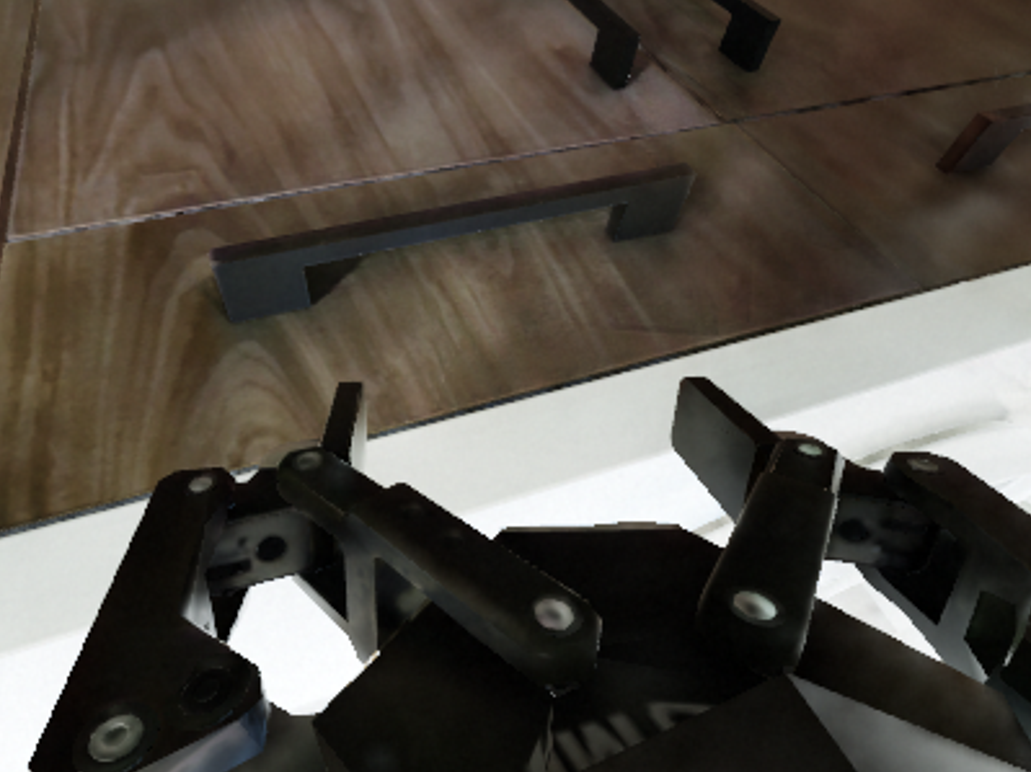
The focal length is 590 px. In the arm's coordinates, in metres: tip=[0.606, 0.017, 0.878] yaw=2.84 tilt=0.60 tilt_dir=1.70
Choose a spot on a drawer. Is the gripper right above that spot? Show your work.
Drawer: pixel (574, 238)
Where the gripper would land: above the image
Error right in the image ≈ 0.085 m
Error up in the image ≈ -0.051 m
Image right, in the arm's axes = (cos(yaw), sin(yaw)) = (cos(2.84), sin(2.84)) = (-0.955, 0.297)
Image up, in the arm's axes = (-sin(yaw), cos(yaw)) = (-0.297, -0.955)
Move = error right × image right + error up × image up = 0.085 × (-0.955, 0.297) + (-0.051) × (-0.297, -0.955) = (-0.066, 0.074) m
Target = tip + move = (0.606, 0.017) + (-0.066, 0.074) = (0.540, 0.091) m
Distance to move = √((-0.066)² + 0.074²) = 0.099 m
Lined up (within 0.02 m)? 0.099 ≥ 0.02, so no
